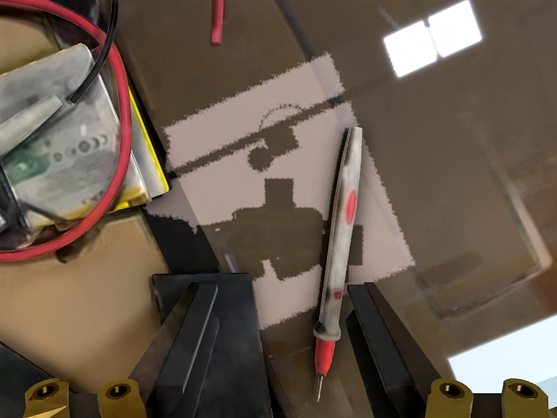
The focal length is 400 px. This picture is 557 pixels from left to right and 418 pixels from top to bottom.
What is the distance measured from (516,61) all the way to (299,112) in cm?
10.7

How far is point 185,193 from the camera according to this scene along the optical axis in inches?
8.00

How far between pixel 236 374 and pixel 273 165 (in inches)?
4.43

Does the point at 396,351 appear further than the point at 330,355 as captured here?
No

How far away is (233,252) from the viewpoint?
208mm

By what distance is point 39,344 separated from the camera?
0.724 feet

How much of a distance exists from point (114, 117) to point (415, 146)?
14.5cm

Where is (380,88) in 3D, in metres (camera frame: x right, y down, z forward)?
(0.050, -0.058, 0.196)

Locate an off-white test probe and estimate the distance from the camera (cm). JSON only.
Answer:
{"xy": [30, 123], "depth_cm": 17.6}

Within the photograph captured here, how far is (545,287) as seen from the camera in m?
0.212

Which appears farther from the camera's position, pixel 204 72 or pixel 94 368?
pixel 94 368

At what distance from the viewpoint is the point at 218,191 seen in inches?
8.00

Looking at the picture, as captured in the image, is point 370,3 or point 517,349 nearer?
point 370,3

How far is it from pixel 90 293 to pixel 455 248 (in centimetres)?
19.5

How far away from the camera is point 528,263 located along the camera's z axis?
0.687ft

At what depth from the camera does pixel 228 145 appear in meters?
0.200

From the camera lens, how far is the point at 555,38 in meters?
0.193

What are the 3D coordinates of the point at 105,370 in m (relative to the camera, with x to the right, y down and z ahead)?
(-0.096, 0.089, 0.223)
